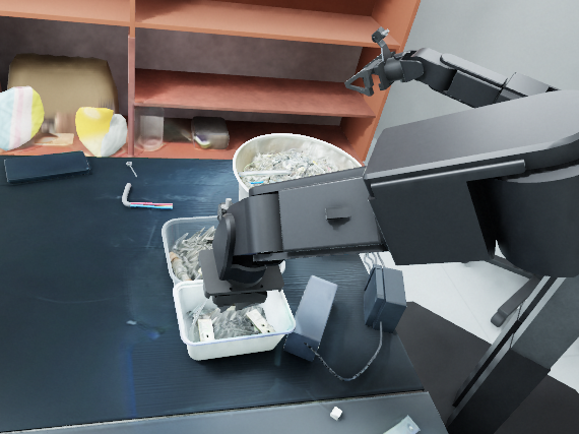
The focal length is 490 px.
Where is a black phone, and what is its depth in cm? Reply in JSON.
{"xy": [28, 166], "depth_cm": 99.9}
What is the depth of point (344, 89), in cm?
250.0
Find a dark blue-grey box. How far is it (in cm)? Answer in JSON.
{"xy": [311, 312], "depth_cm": 76.0}
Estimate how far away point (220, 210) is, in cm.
67.3
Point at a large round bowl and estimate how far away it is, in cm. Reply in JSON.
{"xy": [253, 145], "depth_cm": 103.4}
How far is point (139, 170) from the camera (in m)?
1.063
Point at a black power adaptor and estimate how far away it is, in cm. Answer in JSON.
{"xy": [383, 282], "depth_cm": 81.2}
